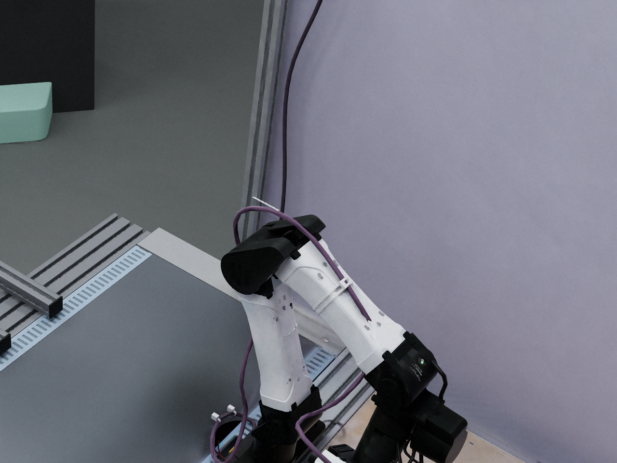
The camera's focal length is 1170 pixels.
Does the surface at (474, 286) sit beyond the 3 metres mark from the camera? Answer: no
The surface at (462, 16) or the surface at (248, 387): which one is farther away from the camera? Answer: I think the surface at (248, 387).
Checking: how far is the surface at (592, 167) from my camera right now? (Unit: metres) Answer: The depth is 1.59 metres.
Given 0.8 metres, is the surface at (504, 276) nearer the camera than that? Answer: no
Tell me the distance between the surface at (504, 276) and the surface at (248, 387). (Unit: metres) Answer: About 0.45 metres, straight-line.
Determine whether the surface at (373, 282) is located at a distance greater than 0.9 metres from the camera. Answer: yes
Checking: how far is the surface at (366, 305) from my camera right now? (Unit: metres) Answer: I'd say 1.51 metres.
